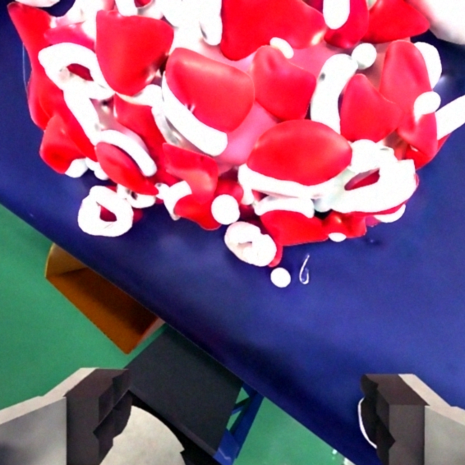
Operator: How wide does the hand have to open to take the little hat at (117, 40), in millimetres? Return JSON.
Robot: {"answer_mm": 47}
